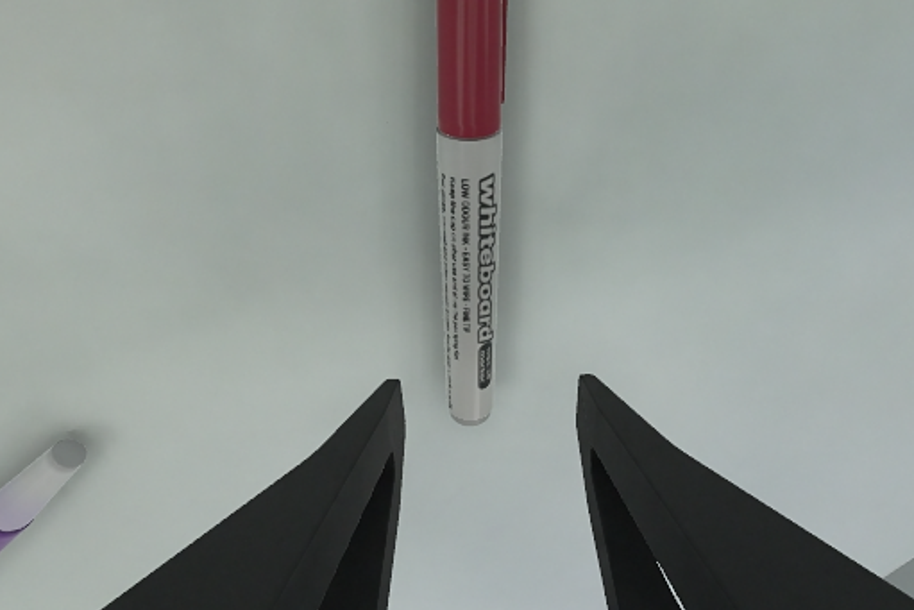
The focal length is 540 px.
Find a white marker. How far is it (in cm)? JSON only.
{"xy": [465, 263], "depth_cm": 14.6}
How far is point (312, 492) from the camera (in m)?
0.07
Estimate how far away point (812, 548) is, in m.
0.06
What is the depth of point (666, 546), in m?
0.07
